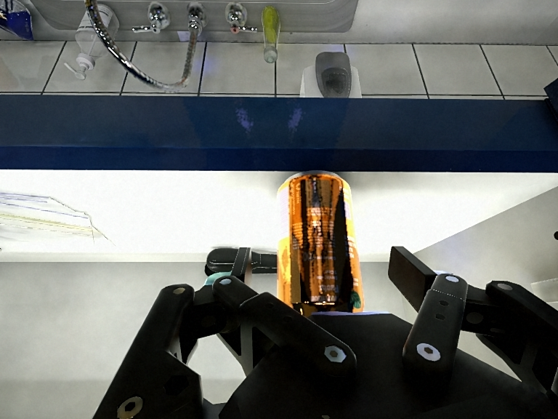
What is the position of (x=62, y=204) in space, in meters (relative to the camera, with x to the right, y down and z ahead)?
(-0.202, -0.005, 0.239)

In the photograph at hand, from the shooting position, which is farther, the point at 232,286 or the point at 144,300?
the point at 144,300

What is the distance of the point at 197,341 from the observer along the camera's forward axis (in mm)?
110

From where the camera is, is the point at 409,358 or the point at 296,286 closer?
the point at 409,358

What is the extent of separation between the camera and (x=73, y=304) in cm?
46.3

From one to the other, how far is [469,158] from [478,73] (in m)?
0.74

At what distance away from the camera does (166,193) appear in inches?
8.80

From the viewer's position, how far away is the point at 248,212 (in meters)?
0.26

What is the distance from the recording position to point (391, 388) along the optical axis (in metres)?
0.07

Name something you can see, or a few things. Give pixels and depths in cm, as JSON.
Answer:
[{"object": "faucet spout", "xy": [180, 84], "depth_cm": 55.6}, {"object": "dish soap bottle", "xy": [271, 25], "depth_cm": 63.0}]

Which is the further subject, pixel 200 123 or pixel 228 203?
pixel 228 203

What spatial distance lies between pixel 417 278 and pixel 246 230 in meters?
0.22

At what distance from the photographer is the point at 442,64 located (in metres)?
0.72

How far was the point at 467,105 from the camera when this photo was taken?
21.9 centimetres

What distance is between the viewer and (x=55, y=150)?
193 mm

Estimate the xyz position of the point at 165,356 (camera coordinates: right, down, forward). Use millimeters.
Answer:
(-32, 41, 72)

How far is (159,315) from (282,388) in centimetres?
4.9

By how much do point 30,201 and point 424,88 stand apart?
0.83 metres
